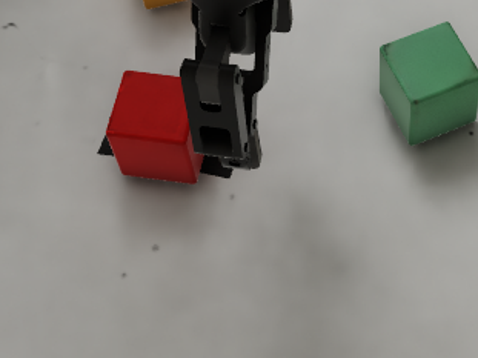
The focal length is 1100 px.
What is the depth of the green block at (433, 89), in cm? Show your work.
Actual size ≈ 6.4 cm
Edge pixels: (411, 34), (449, 130)
Apparent size = √((449 - 411)² + (130 - 34)²) = 103 px
Depth = focal length × actual size / apparent size = 1100 × 6.4 / 103 = 68.3 cm
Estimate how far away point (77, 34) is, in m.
0.720
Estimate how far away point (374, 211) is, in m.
0.667
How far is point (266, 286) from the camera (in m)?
0.644
